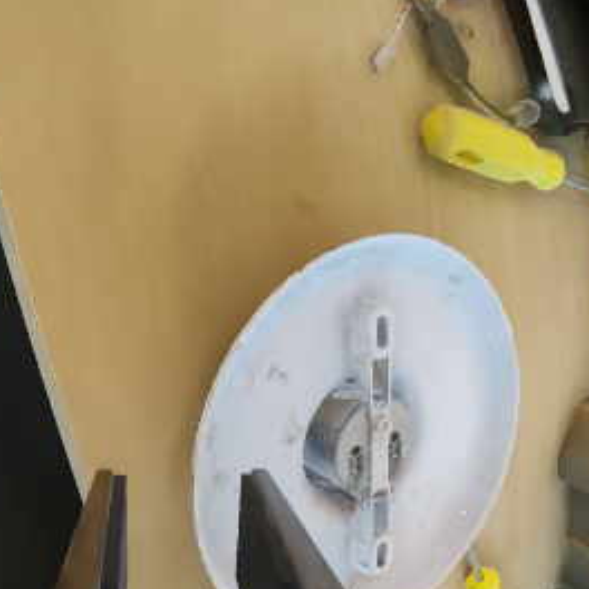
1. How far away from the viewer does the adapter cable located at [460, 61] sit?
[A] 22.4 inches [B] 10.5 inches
B
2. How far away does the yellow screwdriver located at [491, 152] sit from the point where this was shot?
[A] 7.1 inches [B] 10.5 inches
B
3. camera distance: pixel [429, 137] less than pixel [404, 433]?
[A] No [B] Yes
A
